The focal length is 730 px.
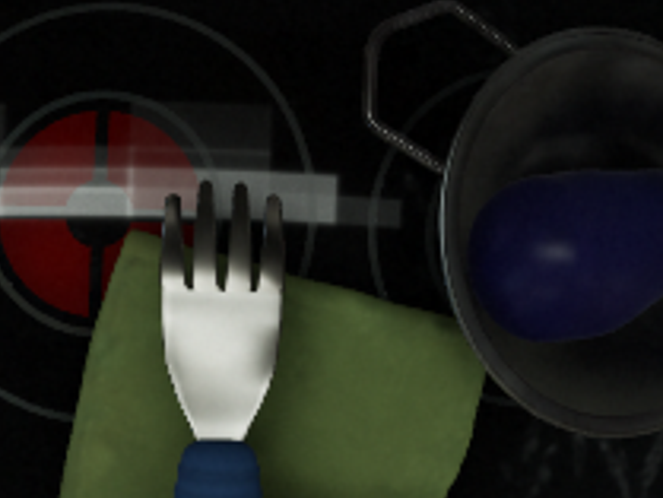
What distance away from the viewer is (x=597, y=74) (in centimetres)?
17.2

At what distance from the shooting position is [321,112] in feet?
0.590

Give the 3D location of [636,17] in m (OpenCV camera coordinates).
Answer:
(0.088, -0.069, 0.192)

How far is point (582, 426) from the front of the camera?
0.531 feet

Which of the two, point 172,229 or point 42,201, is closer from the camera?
point 172,229

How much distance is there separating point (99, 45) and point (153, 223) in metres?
0.047

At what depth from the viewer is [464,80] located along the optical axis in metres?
0.185

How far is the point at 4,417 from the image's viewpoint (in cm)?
17.0

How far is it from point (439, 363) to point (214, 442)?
6.2 centimetres

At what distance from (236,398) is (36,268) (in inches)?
2.55

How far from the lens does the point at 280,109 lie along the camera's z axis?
178 millimetres

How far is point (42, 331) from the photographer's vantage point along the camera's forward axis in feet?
0.561

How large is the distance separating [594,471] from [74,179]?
0.165m

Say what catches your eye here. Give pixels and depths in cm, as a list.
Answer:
- fork (233, 372): 14.7 cm
- eggplant (569, 268): 14.6 cm

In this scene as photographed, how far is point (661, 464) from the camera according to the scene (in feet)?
0.659

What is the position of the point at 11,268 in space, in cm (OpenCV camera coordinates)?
(-8.0, 0.3, 16.9)
